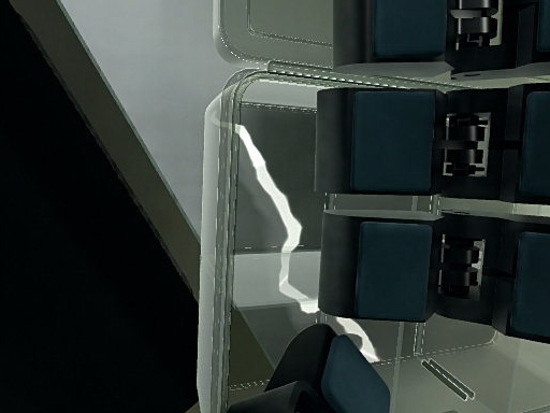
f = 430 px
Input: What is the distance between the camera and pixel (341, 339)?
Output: 101 mm
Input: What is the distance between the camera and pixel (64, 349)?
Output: 468 mm
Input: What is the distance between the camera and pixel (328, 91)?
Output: 99 mm
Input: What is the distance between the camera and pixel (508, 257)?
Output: 96 mm
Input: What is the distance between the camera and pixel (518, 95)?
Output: 94 mm
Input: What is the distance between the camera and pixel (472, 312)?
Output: 104 mm
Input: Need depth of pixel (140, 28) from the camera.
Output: 134 mm
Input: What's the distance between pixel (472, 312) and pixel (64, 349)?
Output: 474 mm
